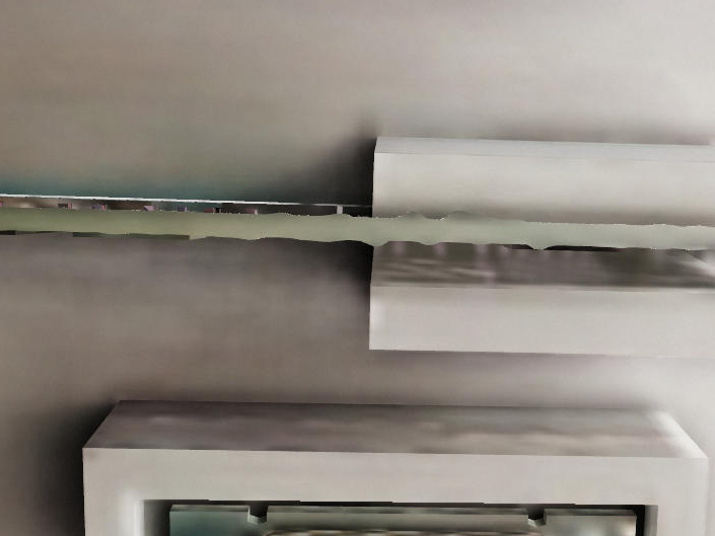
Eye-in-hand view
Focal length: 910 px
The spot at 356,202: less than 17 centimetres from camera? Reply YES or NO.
YES
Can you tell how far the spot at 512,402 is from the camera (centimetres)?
9.7 centimetres
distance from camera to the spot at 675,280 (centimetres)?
7.4 centimetres
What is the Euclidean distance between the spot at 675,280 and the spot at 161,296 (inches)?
2.0 inches
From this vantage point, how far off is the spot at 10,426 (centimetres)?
9.9 centimetres
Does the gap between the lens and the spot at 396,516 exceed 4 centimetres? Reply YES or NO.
YES
